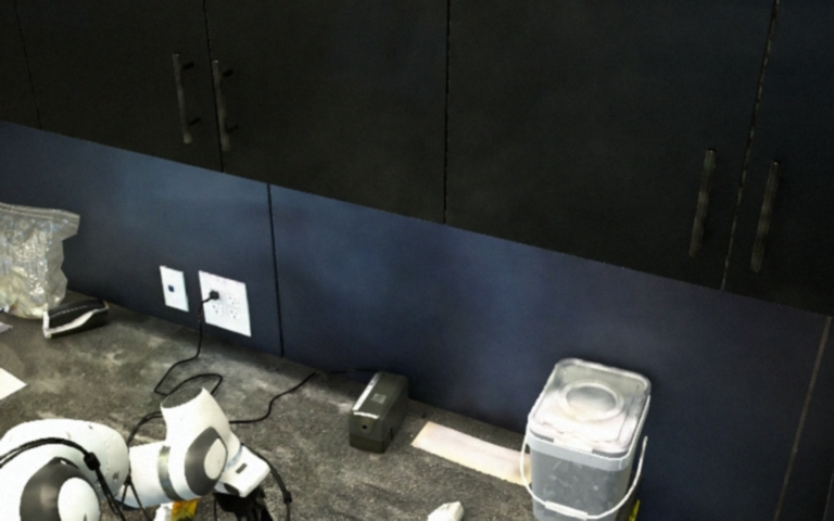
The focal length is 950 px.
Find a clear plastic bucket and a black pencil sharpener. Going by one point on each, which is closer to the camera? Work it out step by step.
Clear plastic bucket: at (579, 472), depth ≈ 171.2 cm
Black pencil sharpener: at (384, 396), depth ≈ 201.3 cm
Compare the depths: 171.2 < 201.3
Closer: clear plastic bucket
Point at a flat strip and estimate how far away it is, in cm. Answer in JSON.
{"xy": [502, 469], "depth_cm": 196.2}
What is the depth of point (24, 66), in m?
1.773
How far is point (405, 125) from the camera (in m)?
1.447
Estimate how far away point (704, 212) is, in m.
1.251
